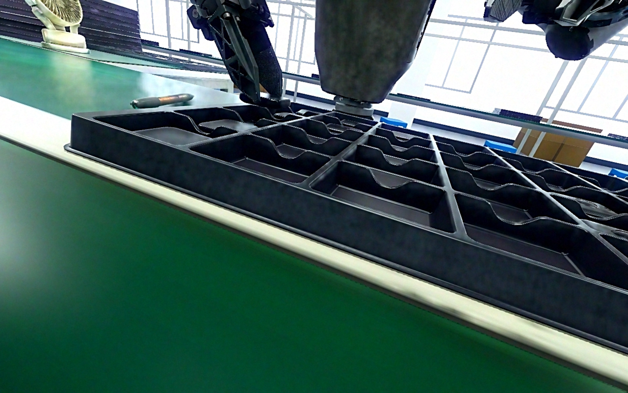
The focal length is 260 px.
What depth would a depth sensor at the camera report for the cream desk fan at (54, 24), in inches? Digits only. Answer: 28.3
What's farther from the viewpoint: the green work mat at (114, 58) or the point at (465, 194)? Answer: green work mat at (114, 58)
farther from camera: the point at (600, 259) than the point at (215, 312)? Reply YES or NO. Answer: YES.
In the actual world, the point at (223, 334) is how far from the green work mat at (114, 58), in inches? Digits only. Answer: 40.3
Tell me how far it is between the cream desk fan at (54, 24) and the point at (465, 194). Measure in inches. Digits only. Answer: 43.3
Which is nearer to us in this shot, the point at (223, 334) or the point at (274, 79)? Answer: point at (223, 334)
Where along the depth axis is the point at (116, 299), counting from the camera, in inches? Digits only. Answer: 3.1
